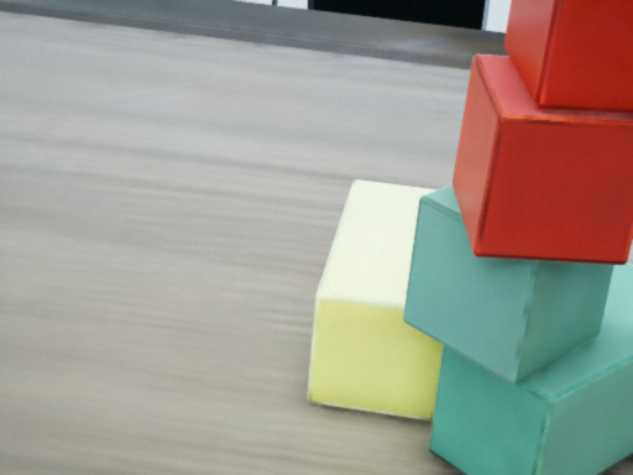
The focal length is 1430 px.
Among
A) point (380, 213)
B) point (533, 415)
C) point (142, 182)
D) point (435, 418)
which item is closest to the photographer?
point (533, 415)

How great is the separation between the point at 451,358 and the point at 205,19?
0.268 metres

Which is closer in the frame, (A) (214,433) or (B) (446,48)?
(A) (214,433)

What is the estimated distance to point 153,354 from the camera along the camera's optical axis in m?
0.334

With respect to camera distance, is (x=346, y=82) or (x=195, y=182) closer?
(x=195, y=182)

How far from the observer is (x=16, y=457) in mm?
296

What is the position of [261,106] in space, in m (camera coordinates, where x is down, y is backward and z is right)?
(-0.043, -0.470, -0.018)

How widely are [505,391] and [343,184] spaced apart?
149 mm

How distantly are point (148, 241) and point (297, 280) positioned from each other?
43 millimetres

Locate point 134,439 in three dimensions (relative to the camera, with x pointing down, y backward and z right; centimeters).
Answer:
(4.3, -30.4, -3.9)

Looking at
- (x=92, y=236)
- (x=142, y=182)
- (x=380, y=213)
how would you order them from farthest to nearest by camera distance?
(x=142, y=182) → (x=92, y=236) → (x=380, y=213)

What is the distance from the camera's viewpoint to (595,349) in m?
0.294

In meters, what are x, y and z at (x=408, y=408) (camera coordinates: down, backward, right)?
(0.038, -0.317, 0.020)

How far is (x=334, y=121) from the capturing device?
0.464 meters

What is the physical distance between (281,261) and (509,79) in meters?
0.130

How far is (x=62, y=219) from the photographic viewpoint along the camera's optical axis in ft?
1.280

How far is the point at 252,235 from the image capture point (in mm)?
390

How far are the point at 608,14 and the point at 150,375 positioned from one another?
0.458 feet

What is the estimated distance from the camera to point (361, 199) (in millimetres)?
349

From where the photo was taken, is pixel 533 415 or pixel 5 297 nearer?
pixel 533 415

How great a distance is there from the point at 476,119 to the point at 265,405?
0.296ft

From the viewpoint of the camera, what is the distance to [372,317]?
0.308 m

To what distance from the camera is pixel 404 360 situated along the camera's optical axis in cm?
31.1
